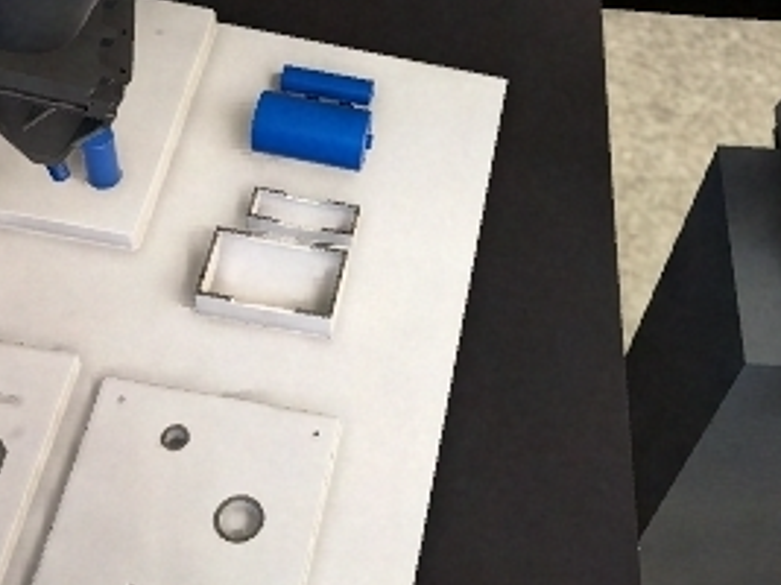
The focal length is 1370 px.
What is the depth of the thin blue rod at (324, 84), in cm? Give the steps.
Actual size ≈ 5.1 cm
Edges: (281, 77), (374, 93)
Size in pixels = √((374 - 281)² + (93 - 77)²) = 94 px
Depth = focal length × actual size / size in pixels = 1370 × 5.1 / 94 = 74.3 cm
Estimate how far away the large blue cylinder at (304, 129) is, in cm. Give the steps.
Actual size ≈ 6.0 cm
Edges: (254, 120), (371, 142)
Size in pixels = √((371 - 254)² + (142 - 120)²) = 119 px
Depth = focal length × actual size / size in pixels = 1370 × 6.0 / 119 = 69.1 cm
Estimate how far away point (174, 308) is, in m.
0.669
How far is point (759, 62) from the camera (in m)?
1.990
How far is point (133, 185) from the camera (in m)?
0.688
